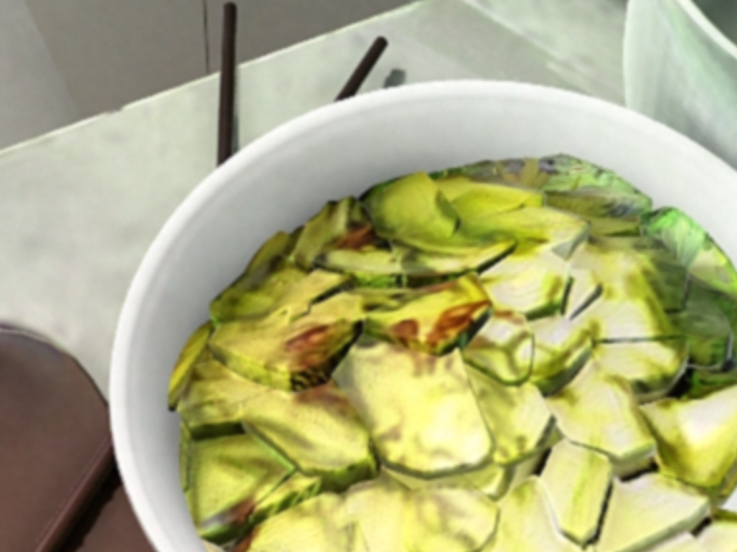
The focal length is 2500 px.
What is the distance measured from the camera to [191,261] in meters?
0.605

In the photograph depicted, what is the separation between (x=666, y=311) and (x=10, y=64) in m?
1.173

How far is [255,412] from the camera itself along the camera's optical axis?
0.580 metres

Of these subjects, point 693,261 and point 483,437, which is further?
point 693,261

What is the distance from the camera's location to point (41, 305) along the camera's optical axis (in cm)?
66.2

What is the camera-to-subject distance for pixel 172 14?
4.103 feet

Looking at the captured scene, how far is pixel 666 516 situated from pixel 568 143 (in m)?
0.110

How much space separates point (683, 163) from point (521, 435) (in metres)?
0.098

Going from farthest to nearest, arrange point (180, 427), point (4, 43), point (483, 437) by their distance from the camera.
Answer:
1. point (4, 43)
2. point (180, 427)
3. point (483, 437)

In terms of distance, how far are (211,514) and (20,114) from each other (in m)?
1.147

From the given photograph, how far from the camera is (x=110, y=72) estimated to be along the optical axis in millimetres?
1462

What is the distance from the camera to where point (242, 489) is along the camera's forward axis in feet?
1.892

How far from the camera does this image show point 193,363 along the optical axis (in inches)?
23.78

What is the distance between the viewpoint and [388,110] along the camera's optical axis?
0.626 meters

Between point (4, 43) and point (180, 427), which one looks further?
point (4, 43)

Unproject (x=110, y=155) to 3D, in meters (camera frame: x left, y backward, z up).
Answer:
(0.071, -0.690, 0.033)

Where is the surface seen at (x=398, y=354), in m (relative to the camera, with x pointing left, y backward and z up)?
(-0.007, -0.575, -0.018)

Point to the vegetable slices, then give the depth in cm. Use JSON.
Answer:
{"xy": [240, 350], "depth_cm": 59.3}
